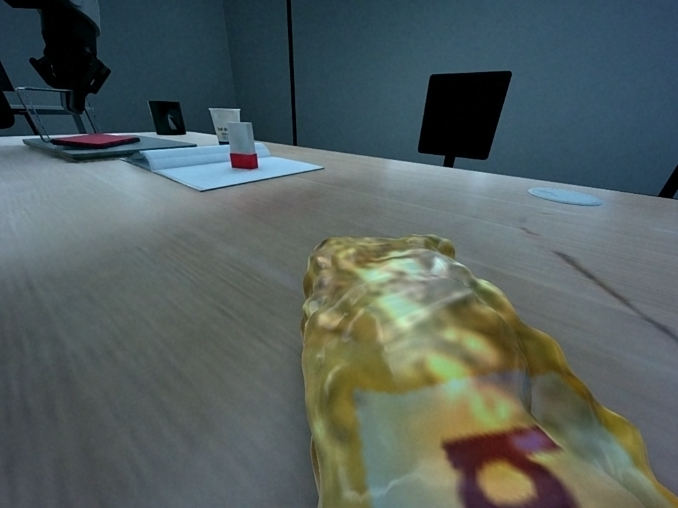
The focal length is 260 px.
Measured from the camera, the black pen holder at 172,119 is 84.6 centimetres away.
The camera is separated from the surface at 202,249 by 18.0 centimetres.
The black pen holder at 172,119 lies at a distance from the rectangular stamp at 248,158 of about 67.4 centimetres.
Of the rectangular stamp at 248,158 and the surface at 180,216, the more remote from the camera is the rectangular stamp at 248,158.
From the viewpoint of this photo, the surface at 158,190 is 30.0 centimetres away.
